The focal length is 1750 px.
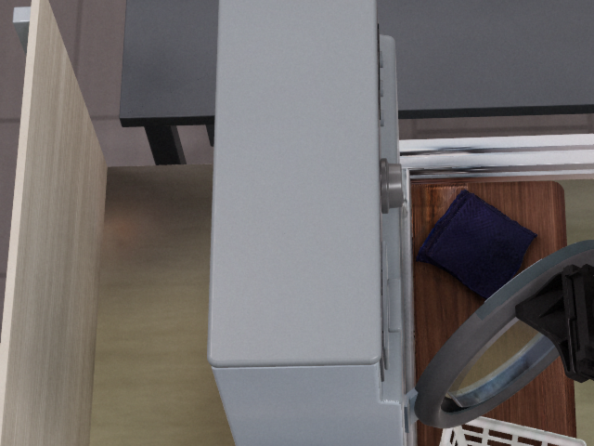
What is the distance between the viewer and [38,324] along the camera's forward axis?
179.3 centimetres

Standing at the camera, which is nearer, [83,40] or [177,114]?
[177,114]

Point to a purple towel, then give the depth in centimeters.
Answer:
[465, 240], 198.3 centimeters

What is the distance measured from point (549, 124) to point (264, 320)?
1684 mm

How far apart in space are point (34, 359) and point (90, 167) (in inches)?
15.34

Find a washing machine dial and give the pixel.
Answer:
(393,183)

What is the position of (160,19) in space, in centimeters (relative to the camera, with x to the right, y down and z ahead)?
(-18.1, -26.9, 231.2)

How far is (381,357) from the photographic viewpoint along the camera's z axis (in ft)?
4.757

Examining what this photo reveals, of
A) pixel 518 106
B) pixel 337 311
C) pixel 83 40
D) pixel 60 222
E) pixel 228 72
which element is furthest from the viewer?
pixel 83 40

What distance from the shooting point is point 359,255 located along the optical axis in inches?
57.54

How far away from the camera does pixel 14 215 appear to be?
172.6 centimetres

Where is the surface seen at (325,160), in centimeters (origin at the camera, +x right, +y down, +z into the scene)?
(2.4, -5.4, 150.5)

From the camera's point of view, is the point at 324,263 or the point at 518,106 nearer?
the point at 324,263

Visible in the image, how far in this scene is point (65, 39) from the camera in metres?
3.193

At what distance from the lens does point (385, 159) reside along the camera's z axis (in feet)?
5.060

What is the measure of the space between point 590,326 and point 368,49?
31.3cm

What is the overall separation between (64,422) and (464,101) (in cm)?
67.4

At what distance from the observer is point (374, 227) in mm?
1472

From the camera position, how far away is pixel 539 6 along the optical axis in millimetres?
2279
